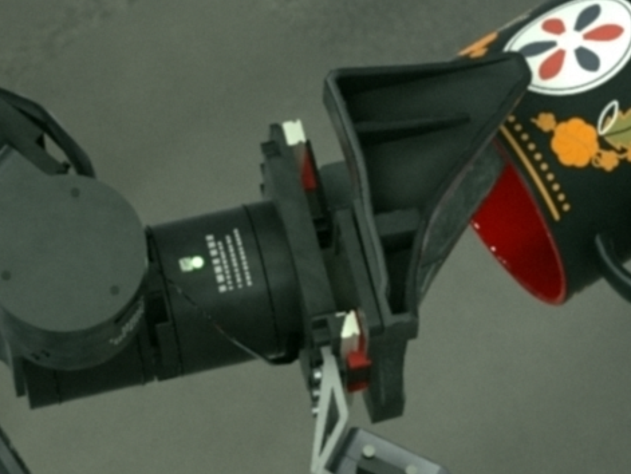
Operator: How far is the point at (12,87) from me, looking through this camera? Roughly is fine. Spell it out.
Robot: One hundred eighty-one centimetres.
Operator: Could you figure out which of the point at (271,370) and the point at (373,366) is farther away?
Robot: The point at (271,370).
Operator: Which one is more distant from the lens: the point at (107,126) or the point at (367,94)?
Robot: The point at (107,126).
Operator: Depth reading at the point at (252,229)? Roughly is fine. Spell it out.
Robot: One hundred thirty-one centimetres.
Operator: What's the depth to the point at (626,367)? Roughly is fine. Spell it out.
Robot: One hundred seventy-four centimetres.
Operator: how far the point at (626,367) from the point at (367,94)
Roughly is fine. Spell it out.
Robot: Forty-six centimetres.
